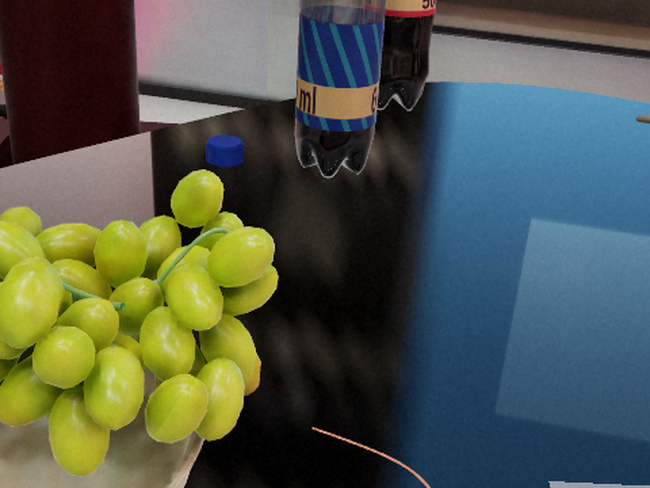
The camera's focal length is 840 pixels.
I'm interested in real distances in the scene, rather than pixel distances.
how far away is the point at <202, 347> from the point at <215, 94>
approximately 1.723 m
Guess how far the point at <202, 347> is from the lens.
approximately 0.340 m
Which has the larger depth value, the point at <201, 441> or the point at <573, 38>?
the point at <573, 38>
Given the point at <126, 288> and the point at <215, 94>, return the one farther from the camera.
the point at <215, 94>
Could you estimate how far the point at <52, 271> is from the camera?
approximately 0.286 m
